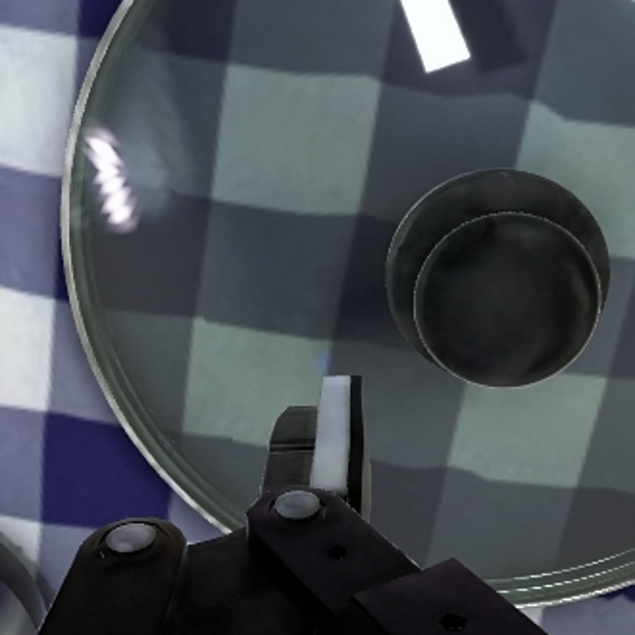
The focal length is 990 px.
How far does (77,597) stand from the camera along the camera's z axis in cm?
10.3

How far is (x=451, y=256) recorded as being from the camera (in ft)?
0.79

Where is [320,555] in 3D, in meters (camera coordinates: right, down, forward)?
(0.000, 0.026, 0.109)

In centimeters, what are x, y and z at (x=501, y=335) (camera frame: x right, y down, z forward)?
(4.5, 0.4, 24.0)

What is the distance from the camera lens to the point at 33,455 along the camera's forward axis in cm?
32.8

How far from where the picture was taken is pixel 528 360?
0.24 meters

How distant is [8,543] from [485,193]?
0.20 meters

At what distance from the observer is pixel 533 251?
9.31 inches

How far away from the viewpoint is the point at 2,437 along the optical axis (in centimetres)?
32.6

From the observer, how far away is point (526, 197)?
0.25m

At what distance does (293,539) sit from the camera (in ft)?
0.37

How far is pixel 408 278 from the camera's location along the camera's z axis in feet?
0.86

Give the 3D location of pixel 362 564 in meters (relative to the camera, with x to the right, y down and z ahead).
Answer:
(0.005, 0.026, 0.107)
